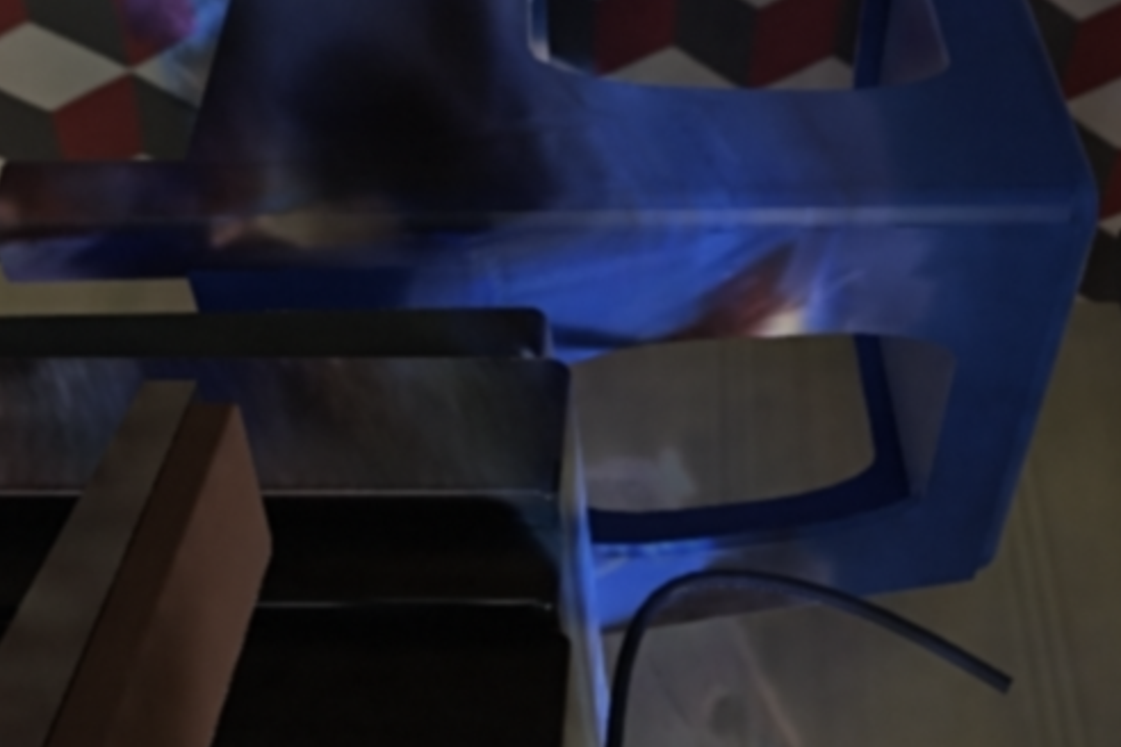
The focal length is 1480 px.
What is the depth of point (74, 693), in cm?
8.3
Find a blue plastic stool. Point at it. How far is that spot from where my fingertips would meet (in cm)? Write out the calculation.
Where the fingertips would meet: at (765, 473), depth: about 10.8 cm
Blue plastic stool: at (367, 183), depth: about 59.2 cm
Forward = object depth - fingertip depth = 59.2 - 10.8 = 48.4 cm
Right of the fingertips: about -13.8 cm
Down from the fingertips: about -4.8 cm
Distance = sqrt(forward^2 + right^2 + down^2) = sqrt(48.4^2 + (-13.8)^2 + (-4.8)^2) = 50.6 cm
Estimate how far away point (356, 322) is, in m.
0.55
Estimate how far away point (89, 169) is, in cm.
57.9
